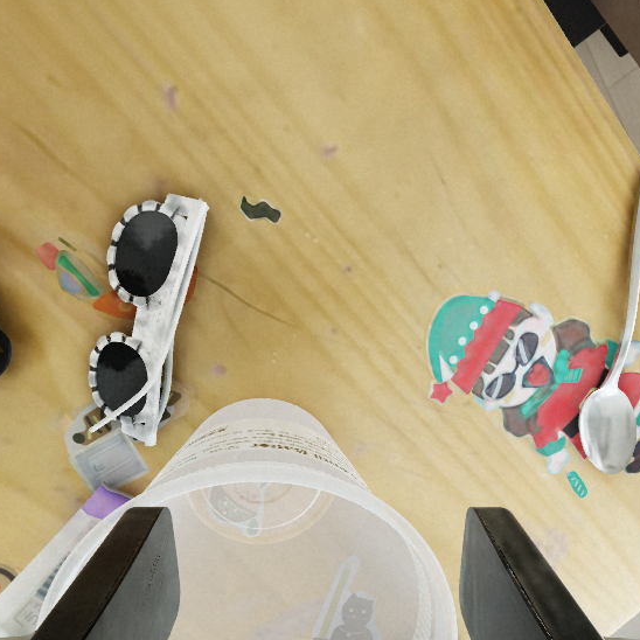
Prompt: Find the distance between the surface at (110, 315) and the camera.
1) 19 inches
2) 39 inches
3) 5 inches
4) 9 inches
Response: 4

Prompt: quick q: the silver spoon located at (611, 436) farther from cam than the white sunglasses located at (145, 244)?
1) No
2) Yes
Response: 2

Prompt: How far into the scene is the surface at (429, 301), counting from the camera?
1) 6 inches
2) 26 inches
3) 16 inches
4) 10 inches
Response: 4

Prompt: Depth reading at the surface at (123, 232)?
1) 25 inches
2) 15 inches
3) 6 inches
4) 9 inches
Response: 4

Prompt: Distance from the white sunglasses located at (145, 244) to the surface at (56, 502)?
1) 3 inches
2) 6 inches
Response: 2

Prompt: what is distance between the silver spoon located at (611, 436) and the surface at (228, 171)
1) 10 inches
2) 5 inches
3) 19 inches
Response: 1

